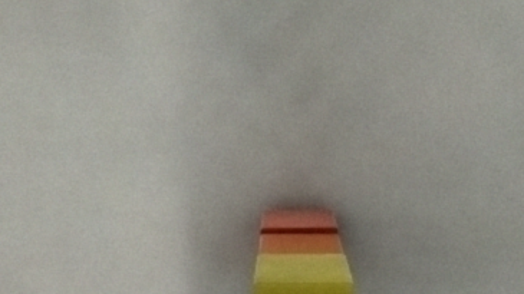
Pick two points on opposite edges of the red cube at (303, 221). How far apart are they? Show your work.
True size ≈ 2.5 cm
Opposite edges: (261, 222), (335, 221)
Size in the image = √((335 − 261)² + (222 − 221)²) = 74 px
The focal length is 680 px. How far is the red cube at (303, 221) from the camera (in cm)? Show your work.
Distance = focal length × true size ÷ size in the image = 680 × 2.5 ÷ 74 = 23.0 cm
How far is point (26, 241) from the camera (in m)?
0.249
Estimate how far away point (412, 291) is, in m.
0.252
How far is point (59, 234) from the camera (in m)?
0.249
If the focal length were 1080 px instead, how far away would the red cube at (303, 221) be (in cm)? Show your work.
Distance = focal length × true size ÷ size in the image = 1080 × 2.5 ÷ 74 = 36.5 cm
